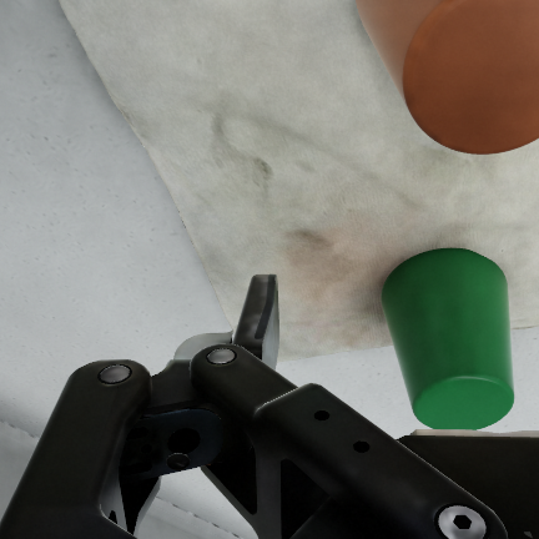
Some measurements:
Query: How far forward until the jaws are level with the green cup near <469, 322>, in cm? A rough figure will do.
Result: 11 centimeters
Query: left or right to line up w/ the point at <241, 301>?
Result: left
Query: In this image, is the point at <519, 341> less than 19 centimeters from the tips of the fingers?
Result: nope
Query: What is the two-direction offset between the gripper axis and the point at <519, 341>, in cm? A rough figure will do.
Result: 10 centimeters to the right, 14 centimeters down
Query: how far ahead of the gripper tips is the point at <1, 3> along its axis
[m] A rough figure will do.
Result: 0.12 meters
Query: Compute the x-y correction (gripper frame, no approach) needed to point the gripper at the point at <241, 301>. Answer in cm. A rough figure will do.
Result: 9 centimeters to the left, 10 centimeters down
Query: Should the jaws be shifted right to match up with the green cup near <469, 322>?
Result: yep
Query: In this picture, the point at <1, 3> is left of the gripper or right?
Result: left
